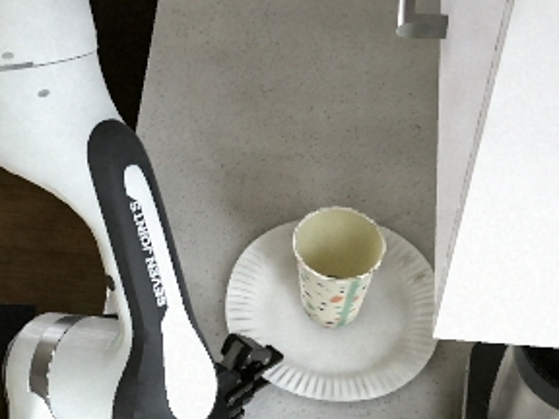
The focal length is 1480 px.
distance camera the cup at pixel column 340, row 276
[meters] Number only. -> 1.54
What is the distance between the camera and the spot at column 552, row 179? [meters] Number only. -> 0.79
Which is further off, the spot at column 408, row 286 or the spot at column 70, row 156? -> spot at column 408, row 286
